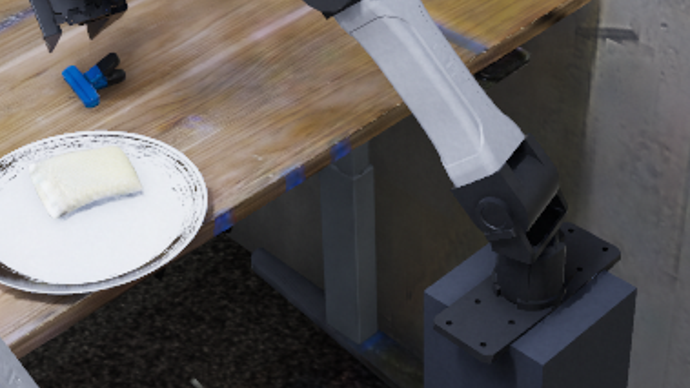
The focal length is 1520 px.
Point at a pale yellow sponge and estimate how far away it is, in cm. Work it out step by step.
Location: (81, 183)
Opposite edges: (36, 193), (130, 161)
Size in pixels = √((130 - 36)² + (193 - 161)²) = 99 px
Real size ≈ 10.5 cm
Distance from the camera = focal length · real size / size in pixels = 1520 · 10.5 / 99 = 161.2 cm
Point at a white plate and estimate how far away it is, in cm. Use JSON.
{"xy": [95, 234], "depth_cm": 155.1}
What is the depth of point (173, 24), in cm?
188.1
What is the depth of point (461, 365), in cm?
144.9
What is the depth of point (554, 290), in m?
1.403
